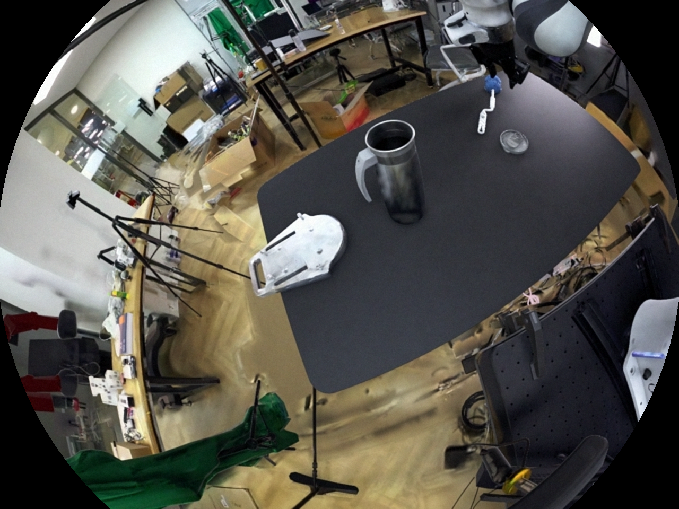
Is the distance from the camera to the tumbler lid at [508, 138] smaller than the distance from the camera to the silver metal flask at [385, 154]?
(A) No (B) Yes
(A) No
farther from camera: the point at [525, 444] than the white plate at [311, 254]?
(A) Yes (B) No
(B) No
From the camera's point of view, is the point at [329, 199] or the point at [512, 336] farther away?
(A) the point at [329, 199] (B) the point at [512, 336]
(A) the point at [329, 199]
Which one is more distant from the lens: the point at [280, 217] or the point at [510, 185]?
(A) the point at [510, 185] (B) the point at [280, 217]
(B) the point at [280, 217]
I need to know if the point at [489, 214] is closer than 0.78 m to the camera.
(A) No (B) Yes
(B) Yes
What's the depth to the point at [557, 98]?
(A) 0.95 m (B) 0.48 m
(B) 0.48 m
